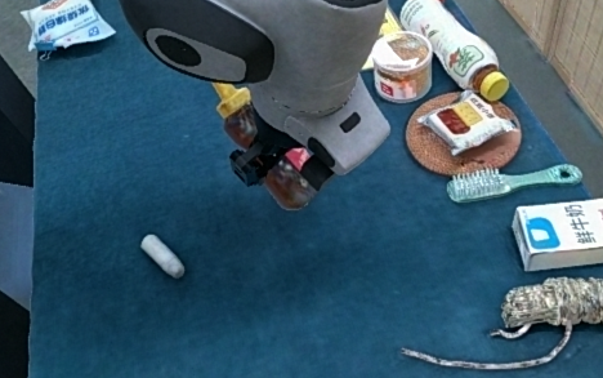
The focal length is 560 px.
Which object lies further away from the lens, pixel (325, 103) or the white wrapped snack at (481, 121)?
I think the white wrapped snack at (481, 121).
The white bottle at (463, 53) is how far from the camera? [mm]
About 787mm from the camera.
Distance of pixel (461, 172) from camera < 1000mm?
Yes.
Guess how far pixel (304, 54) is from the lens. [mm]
I'd say 392mm.
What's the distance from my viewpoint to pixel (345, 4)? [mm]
It's 354mm away.
